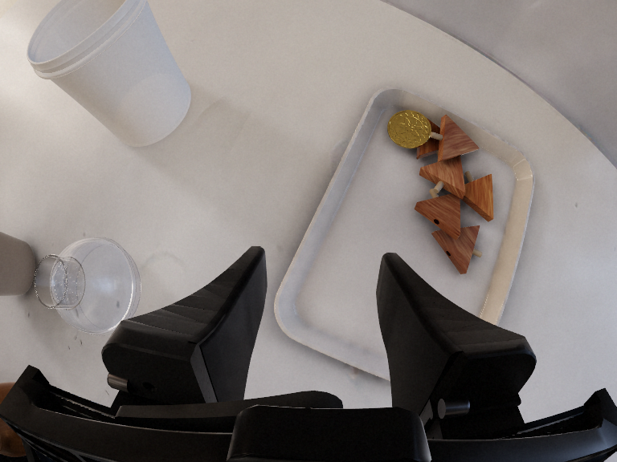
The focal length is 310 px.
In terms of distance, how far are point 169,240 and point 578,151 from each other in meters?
0.453

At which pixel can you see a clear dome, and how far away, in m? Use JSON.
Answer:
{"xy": [91, 287], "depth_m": 0.189}

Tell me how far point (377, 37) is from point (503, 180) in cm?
20.2

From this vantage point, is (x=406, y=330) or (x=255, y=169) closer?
(x=406, y=330)

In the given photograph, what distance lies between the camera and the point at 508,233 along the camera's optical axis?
0.242 metres

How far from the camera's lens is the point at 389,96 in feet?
0.860

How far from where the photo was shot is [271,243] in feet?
0.812

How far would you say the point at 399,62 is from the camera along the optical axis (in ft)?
0.936

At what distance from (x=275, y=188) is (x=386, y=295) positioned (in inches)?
6.65

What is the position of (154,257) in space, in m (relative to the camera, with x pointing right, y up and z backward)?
(-0.132, -0.023, -0.246)

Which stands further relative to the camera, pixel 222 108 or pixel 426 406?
pixel 222 108

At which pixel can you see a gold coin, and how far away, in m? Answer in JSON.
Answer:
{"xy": [412, 126], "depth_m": 0.255}

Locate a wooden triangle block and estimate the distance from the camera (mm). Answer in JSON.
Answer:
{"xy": [482, 192], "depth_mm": 242}

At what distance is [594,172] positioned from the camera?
0.860ft

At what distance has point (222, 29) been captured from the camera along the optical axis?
29.8cm

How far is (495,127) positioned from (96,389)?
0.470 m

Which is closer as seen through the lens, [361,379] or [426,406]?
[426,406]

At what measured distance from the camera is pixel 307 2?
0.307 metres

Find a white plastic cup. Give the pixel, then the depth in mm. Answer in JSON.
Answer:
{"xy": [124, 63], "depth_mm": 168}

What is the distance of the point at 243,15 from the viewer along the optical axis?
11.92 inches

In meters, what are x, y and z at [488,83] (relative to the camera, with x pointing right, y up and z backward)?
(0.200, 0.165, -0.283)
